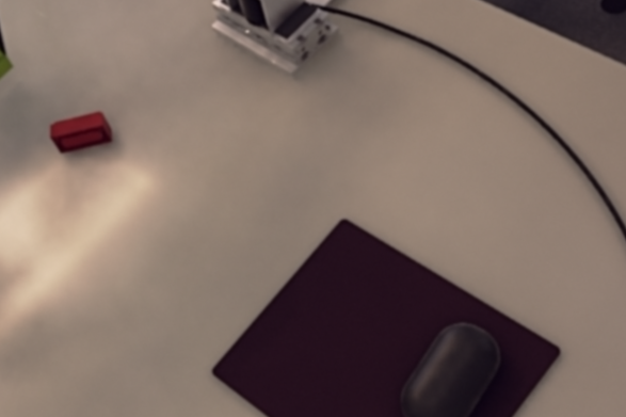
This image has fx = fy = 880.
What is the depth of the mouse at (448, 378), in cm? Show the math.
Real size ≈ 5.8 cm
Opposite edges: (421, 360), (479, 398)
Size in the image = √((479 - 421)² + (398 - 360)²) = 69 px
Distance from the camera = focal length · real size / size in the image = 880 · 5.8 / 69 = 74.0 cm
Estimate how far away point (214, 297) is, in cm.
88.9
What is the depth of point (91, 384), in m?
0.876
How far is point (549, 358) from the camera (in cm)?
78.0
